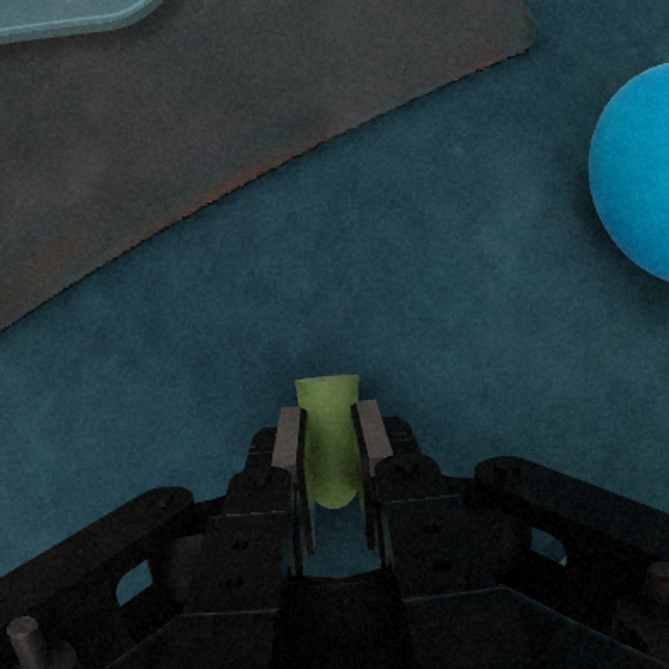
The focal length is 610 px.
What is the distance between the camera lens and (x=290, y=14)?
179 mm

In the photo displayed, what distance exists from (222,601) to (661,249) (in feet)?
0.430

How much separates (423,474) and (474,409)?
0.071 m

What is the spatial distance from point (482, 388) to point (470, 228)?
48 mm

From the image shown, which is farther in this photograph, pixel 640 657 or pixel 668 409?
pixel 668 409

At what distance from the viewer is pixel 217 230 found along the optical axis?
17.7cm

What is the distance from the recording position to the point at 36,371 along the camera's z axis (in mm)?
173

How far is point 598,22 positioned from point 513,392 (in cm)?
13.5

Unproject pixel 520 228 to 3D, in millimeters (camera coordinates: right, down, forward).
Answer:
(56, -32, 178)

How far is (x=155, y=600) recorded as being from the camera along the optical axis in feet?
0.347

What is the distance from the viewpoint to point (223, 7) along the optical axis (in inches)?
7.03

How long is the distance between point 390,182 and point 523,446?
0.289 ft

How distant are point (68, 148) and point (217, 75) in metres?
0.052

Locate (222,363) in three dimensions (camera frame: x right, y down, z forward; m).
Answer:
(-0.033, 0.008, 0.174)

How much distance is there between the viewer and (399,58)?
0.178m

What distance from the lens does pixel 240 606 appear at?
0.223 ft

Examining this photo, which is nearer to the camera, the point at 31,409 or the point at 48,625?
the point at 48,625

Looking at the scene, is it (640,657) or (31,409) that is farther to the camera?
(31,409)

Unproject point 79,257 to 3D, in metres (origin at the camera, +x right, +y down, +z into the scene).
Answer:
(-0.077, -0.024, 0.173)

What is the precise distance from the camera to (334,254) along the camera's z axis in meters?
0.177

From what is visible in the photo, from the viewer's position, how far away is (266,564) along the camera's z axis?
77 millimetres
